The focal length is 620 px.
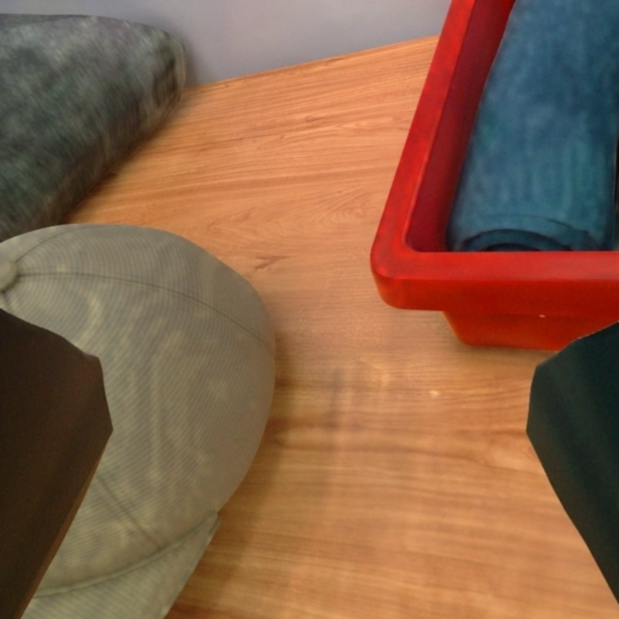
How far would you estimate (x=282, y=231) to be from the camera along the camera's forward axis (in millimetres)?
416

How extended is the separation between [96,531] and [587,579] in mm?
180

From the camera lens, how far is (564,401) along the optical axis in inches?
3.01

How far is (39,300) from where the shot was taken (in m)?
0.24

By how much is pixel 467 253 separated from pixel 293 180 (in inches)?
8.99

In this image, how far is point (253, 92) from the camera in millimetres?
542

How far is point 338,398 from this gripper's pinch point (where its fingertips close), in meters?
0.24

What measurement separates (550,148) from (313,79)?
28.9 cm

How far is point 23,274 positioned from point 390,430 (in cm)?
17.7

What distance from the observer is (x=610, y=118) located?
300mm

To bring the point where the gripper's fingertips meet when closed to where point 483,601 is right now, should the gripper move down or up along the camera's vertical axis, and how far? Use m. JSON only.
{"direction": "down", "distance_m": 0.108}

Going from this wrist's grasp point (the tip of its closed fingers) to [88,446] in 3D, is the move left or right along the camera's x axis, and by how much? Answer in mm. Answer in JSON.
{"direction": "left", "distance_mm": 30}

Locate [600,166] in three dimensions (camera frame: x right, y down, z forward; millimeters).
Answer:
(130, -64, 277)

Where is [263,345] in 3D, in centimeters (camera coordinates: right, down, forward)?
(-2.2, 1.7, 29.3)

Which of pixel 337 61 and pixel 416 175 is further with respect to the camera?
pixel 337 61

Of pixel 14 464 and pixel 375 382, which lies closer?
pixel 14 464

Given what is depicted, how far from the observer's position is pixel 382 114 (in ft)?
1.49

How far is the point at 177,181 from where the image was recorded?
1.641 ft

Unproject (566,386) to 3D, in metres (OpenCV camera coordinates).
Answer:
(0.031, 0.009, 0.076)

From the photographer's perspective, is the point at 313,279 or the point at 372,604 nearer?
the point at 372,604

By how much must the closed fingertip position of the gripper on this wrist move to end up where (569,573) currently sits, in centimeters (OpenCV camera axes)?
(9.7, 9.5, 15.3)

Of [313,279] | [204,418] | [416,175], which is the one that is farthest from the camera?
[313,279]

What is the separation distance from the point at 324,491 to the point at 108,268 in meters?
0.14

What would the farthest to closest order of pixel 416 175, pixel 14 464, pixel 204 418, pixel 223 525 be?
pixel 223 525 > pixel 416 175 > pixel 204 418 > pixel 14 464

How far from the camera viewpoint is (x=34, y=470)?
0.214 feet

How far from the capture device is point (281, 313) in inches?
14.60

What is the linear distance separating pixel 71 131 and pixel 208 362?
0.32 meters
